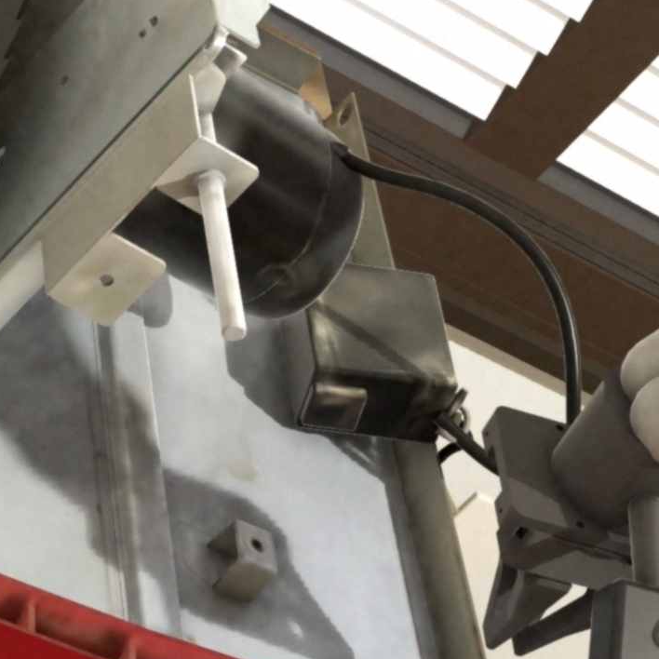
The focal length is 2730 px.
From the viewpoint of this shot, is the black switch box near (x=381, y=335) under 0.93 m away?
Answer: no
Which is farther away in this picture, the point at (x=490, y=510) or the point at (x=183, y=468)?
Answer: the point at (x=490, y=510)
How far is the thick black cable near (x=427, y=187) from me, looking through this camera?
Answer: 1.27 m
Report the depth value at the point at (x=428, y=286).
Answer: 1.38 m
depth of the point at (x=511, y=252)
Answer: 2.43 m
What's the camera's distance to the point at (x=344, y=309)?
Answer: 1.34 m
